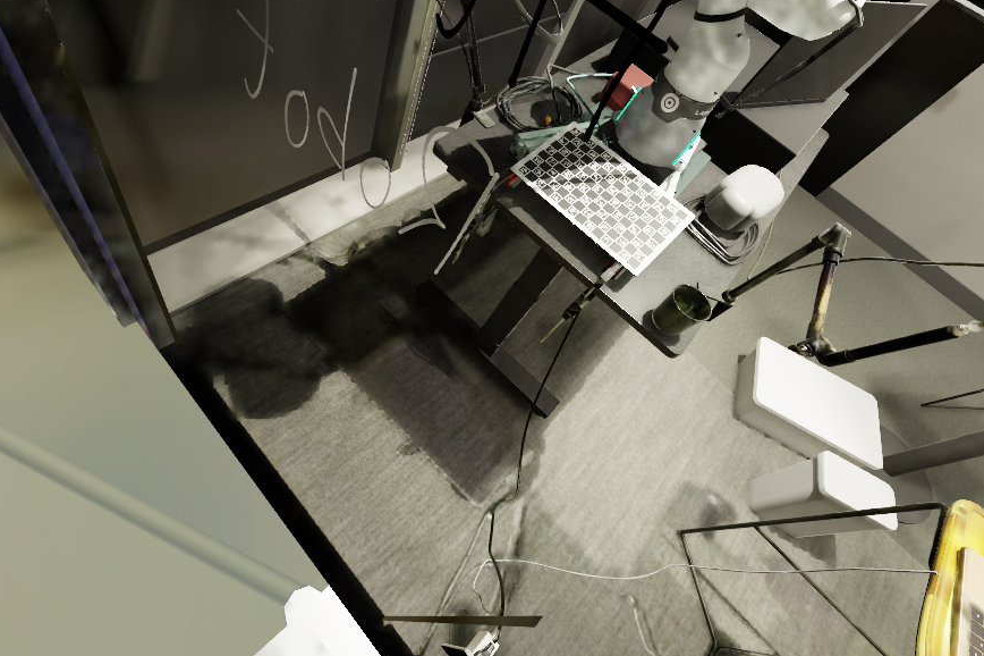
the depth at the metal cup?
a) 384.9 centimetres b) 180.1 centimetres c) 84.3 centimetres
c) 84.3 centimetres
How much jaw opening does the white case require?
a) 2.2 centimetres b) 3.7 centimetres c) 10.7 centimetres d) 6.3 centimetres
c) 10.7 centimetres
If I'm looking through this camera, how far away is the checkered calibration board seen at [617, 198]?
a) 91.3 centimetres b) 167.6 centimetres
a) 91.3 centimetres
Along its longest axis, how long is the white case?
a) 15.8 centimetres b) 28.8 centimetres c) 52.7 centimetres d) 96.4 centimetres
a) 15.8 centimetres
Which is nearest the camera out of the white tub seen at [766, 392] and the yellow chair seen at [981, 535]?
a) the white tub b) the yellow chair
b) the yellow chair
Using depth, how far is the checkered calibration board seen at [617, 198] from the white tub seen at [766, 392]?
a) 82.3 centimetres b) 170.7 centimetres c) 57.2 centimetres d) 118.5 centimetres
d) 118.5 centimetres
